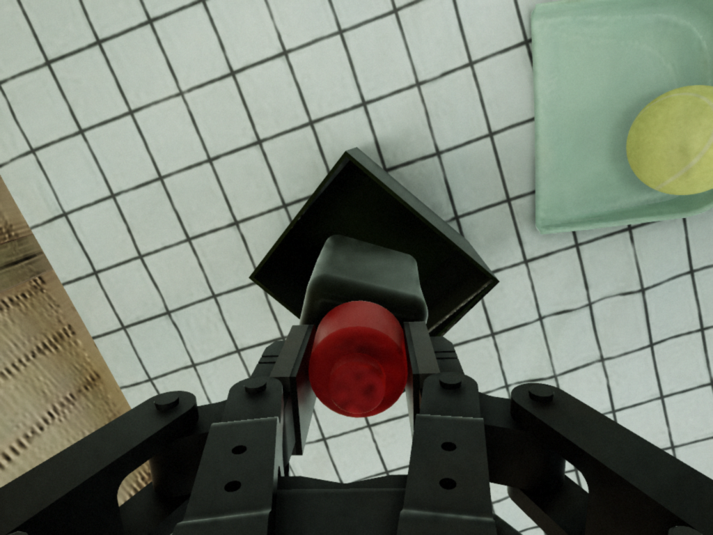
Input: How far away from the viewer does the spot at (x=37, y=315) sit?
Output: 600 mm
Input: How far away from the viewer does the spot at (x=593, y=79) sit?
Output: 319 mm
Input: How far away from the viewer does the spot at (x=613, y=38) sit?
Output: 313 mm
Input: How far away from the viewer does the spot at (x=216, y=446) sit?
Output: 84 mm
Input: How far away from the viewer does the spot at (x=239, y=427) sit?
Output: 90 mm
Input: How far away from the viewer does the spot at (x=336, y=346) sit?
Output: 133 mm
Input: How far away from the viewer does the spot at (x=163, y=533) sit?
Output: 102 mm
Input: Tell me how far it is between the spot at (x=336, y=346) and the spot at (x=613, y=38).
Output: 296 mm
